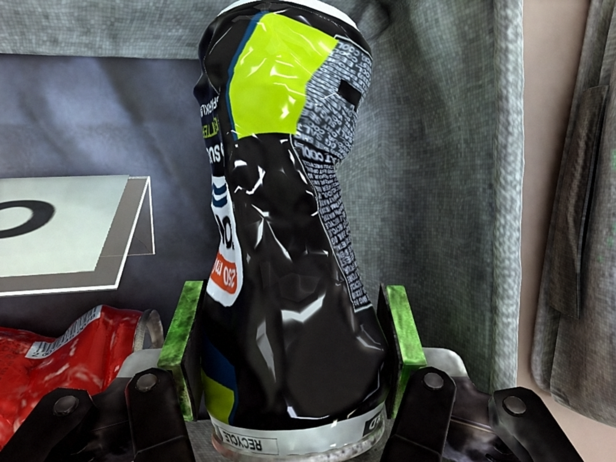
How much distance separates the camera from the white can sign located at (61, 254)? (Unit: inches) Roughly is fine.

5

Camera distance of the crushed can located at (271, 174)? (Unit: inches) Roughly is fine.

5

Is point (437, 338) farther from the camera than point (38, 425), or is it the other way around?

point (437, 338)

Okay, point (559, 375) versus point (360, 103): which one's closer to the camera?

point (360, 103)

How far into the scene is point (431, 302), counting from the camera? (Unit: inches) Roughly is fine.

7

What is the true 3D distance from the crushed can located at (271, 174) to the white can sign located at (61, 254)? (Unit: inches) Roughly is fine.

3

